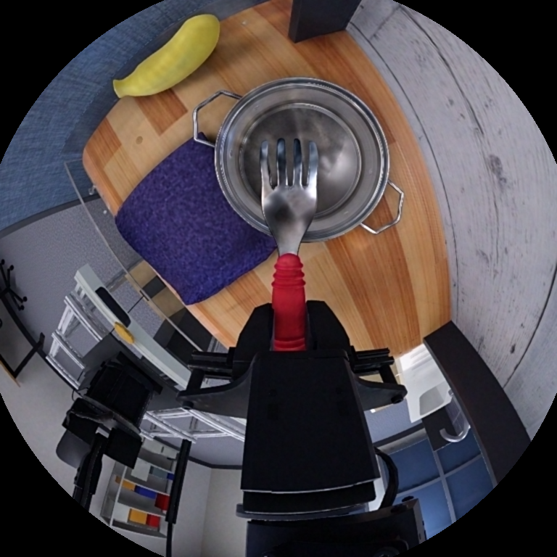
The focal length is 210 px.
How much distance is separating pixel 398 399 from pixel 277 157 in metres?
0.12

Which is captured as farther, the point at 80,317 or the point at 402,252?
the point at 80,317

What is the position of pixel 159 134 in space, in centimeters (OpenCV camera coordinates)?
(-9.0, -10.8, 11.1)

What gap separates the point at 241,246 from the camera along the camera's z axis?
147mm

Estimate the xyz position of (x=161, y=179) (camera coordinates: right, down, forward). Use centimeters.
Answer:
(-8.5, -7.2, 12.2)

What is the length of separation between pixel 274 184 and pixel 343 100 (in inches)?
2.90

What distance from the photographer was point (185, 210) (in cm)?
13.3

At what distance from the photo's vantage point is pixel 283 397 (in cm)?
4.4

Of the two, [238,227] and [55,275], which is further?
[55,275]

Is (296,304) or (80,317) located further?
(80,317)

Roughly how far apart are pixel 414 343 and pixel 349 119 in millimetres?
248

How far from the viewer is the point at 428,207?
136mm

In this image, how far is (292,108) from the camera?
10.6cm

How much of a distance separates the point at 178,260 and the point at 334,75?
0.19 meters

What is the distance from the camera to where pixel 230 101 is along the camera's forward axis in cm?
10.4

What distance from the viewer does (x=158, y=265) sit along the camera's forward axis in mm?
153

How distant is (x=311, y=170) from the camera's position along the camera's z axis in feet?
0.27

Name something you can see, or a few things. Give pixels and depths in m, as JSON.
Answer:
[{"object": "fork", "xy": [279, 207], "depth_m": 0.090}, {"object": "banana", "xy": [169, 70], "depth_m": 0.069}]
